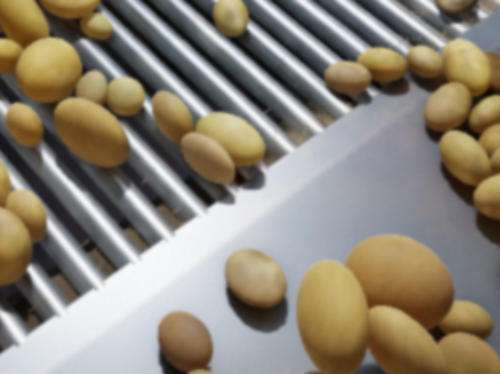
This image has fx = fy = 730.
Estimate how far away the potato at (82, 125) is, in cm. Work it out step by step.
Physical size ~ 6.2 cm
Edges: (56, 108), (127, 156)
Size in pixels = sqrt((127 - 56)**2 + (156 - 108)**2) = 86 px
Distance from the camera = focal length * physical size / size in pixels = 730 * 6.2 / 86 = 52.6 cm
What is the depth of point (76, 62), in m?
0.567
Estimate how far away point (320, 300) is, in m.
0.382
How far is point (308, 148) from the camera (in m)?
0.566
